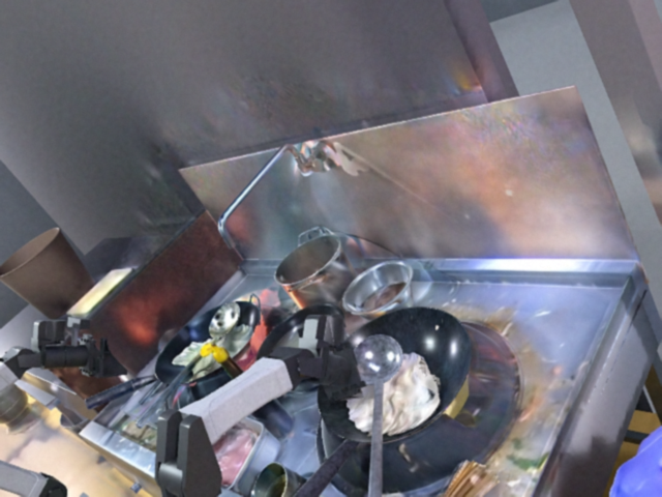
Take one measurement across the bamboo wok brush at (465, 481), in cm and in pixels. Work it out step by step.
Physical size ≈ 6.4 cm
Edges: (454, 475), (486, 493)
Size in pixels = √((486 - 454)² + (493 - 475)²) = 37 px
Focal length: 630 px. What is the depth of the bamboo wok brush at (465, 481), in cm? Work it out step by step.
Distance from the camera = focal length · physical size / size in pixels = 630 · 6.4 / 37 = 109.0 cm
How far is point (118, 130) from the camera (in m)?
2.648
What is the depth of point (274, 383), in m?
1.035
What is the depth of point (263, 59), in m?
1.817
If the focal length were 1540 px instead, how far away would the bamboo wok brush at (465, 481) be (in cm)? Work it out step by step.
Distance from the camera = focal length · physical size / size in pixels = 1540 · 6.4 / 37 = 266.4 cm
